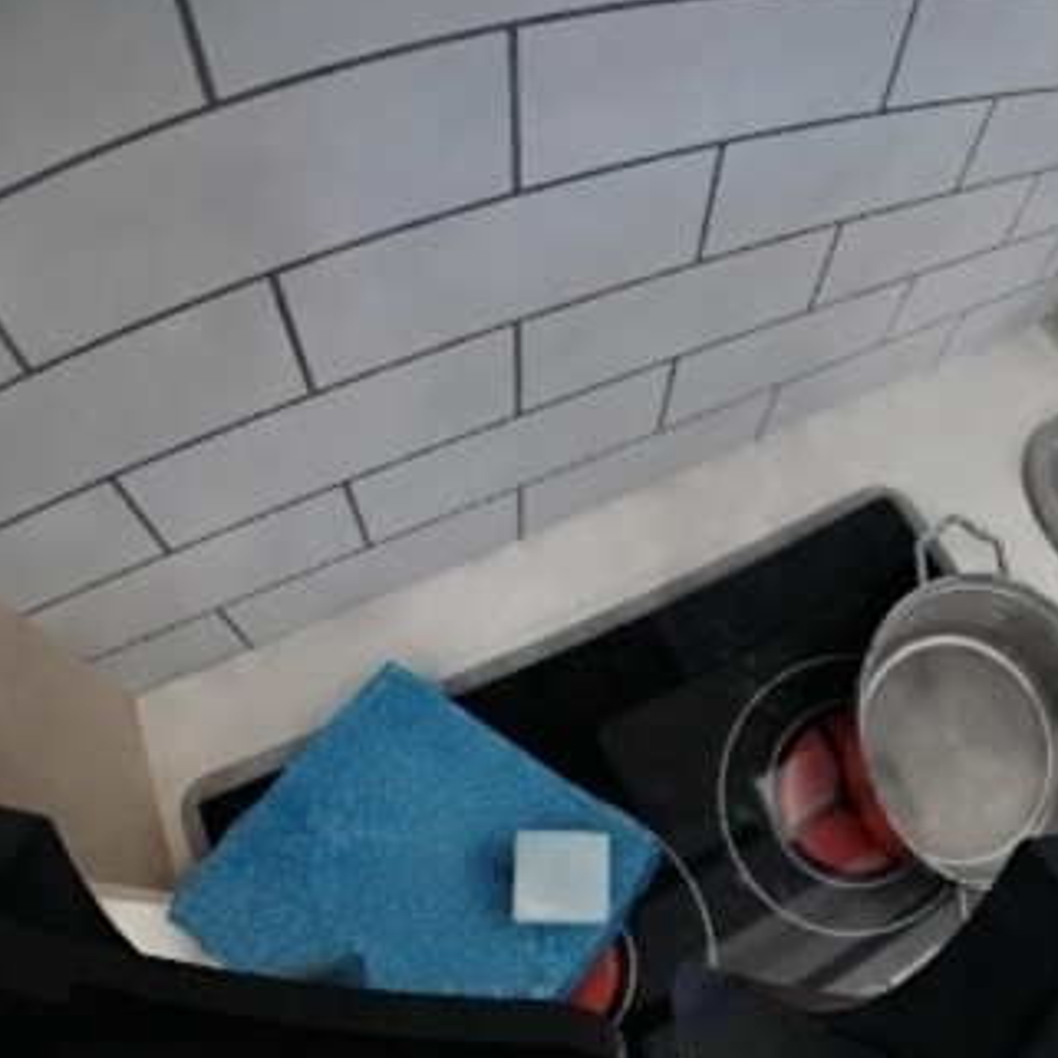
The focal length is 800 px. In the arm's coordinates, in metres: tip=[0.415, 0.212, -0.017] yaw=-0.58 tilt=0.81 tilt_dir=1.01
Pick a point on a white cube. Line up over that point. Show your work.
White cube: at (548, 878)
Where the gripper would land: (523, 962)
Gap right in the image ≈ 0.005 m
Gap up in the image ≈ 0.023 m
Image right, in the arm's axes = (cos(yaw), sin(yaw)) = (cos(-0.58), sin(-0.58)) = (0.836, -0.548)
Image up, in the arm's axes = (-sin(yaw), cos(yaw)) = (0.548, 0.836)
Move = gap right × image right + gap up × image up = 0.005 × (0.836, -0.548) + 0.023 × (0.548, 0.836) = (0.017, 0.016) m
Target = tip + move = (0.415, 0.212) + (0.017, 0.016) = (0.432, 0.228) m
Distance to move = √(0.017² + 0.016²) = 0.023 m
Already lined up (within 0.02 m)? 0.023 ≥ 0.02, so no
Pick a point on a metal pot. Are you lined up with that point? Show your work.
Metal pot: at (1039, 713)
Where the gripper would land: (523, 962)
Gap right in the image ≈ 0.178 m
Gap up in the image ≈ 0.070 m
Image right, in the arm's axes = (cos(yaw), sin(yaw)) = (cos(-0.58), sin(-0.58)) = (0.836, -0.548)
Image up, in the arm's axes = (-sin(yaw), cos(yaw)) = (0.548, 0.836)
Move = gap right × image right + gap up × image up = 0.178 × (0.836, -0.548) + 0.070 × (0.548, 0.836) = (0.187, -0.039) m
Target = tip + move = (0.415, 0.212) + (0.187, -0.039) = (0.602, 0.173) m
Distance to move = √(0.187² + (-0.039)²) = 0.191 m
Lined up (within 0.02 m)? 0.191 ≥ 0.02, so no
